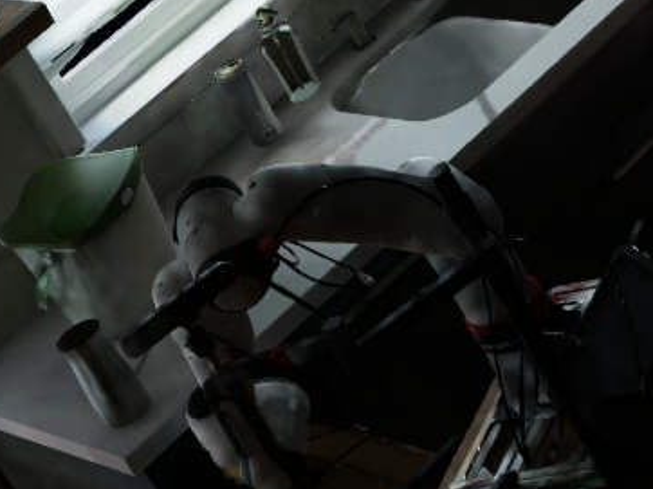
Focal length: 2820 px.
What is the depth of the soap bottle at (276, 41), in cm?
515.2
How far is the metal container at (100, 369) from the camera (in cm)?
439.2
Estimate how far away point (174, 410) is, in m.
4.368
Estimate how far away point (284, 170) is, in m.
3.912
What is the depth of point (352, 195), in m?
3.926
